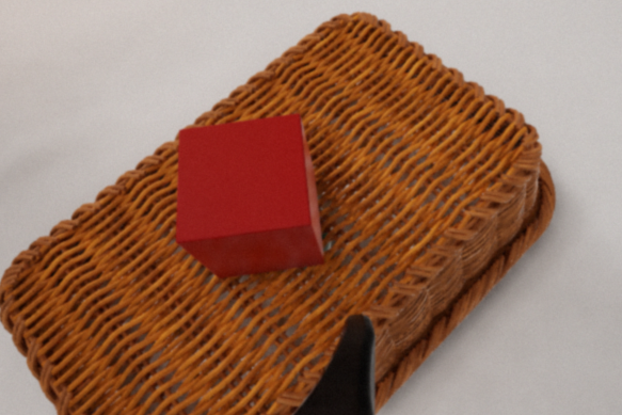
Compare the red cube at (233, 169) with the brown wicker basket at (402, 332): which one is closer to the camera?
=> Between the red cube at (233, 169) and the brown wicker basket at (402, 332), the one that comes first in depth is the red cube.
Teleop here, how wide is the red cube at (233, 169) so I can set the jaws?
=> To fit around the red cube at (233, 169), the fingers should spread 5.1 cm.
